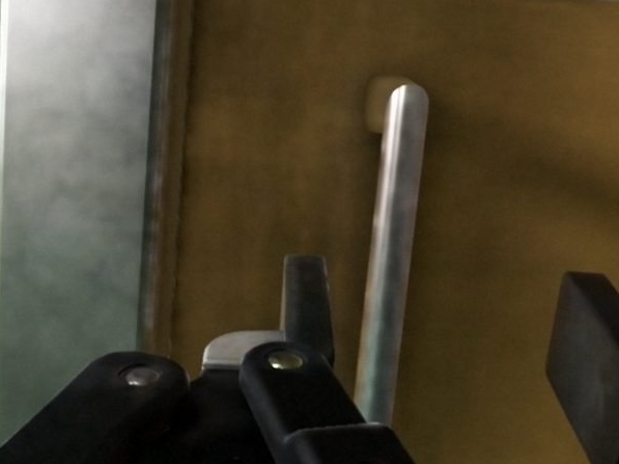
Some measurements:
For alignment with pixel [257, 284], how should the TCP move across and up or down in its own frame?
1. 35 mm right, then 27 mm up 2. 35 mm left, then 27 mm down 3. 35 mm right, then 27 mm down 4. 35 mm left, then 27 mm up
2
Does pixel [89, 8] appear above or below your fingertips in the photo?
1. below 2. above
2
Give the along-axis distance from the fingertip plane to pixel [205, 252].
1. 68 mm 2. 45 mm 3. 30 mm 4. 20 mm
1
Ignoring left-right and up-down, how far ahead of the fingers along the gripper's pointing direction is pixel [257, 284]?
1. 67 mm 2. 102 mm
1
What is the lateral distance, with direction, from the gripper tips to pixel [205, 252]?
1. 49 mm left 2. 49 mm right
1
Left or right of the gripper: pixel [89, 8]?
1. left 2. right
1
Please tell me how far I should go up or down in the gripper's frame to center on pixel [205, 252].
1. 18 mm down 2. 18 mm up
1
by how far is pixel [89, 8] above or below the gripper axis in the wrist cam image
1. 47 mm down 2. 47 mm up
2
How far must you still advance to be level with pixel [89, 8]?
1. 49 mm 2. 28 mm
1
